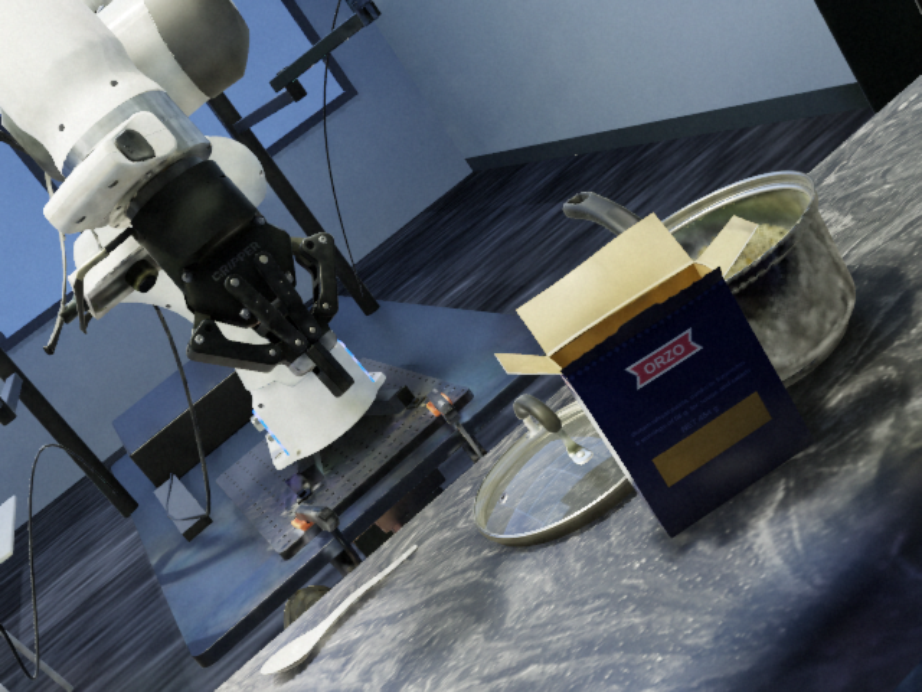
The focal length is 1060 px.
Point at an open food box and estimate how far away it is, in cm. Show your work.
Position in the image: (670, 356)
Edge pixels: (599, 250), (755, 481)
Span in pixels = √((755 − 599)² + (481 − 250)²) = 279 px
Physical span ≈ 17.1 cm
Depth = focal length × physical span ÷ span in pixels = 1060 × 17.1 ÷ 279 = 65.0 cm
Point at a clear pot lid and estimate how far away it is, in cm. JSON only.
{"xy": [539, 479], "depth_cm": 75.9}
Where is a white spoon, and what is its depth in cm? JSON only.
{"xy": [274, 666], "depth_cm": 80.2}
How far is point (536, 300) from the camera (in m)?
0.669
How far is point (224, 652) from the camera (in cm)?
117.5
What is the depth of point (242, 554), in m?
1.347
